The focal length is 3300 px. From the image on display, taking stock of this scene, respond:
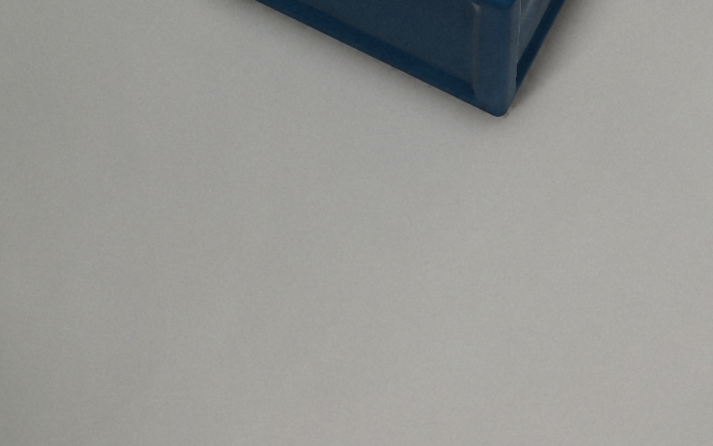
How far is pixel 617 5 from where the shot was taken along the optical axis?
1.766ft

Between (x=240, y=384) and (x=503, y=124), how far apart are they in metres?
0.060

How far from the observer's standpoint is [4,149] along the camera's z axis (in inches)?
21.01

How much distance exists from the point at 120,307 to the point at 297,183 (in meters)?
0.035

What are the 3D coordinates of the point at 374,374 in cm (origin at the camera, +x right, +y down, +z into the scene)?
(0.3, 2.4, 52.2)

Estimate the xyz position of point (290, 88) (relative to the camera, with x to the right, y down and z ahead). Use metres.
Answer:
(-0.011, -0.022, 0.536)

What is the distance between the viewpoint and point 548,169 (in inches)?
20.90

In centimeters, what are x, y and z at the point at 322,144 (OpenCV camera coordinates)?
(-0.6, -1.3, 53.3)

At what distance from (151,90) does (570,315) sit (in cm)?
7.7

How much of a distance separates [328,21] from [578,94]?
0.042m

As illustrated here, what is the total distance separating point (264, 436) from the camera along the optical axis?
20.46 inches

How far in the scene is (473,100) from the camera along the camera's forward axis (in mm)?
529

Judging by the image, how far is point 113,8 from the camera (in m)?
0.540

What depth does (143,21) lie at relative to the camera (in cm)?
53.9

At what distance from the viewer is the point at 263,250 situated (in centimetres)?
52.8

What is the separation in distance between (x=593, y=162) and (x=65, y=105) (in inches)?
3.39

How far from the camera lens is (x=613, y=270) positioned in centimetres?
52.6
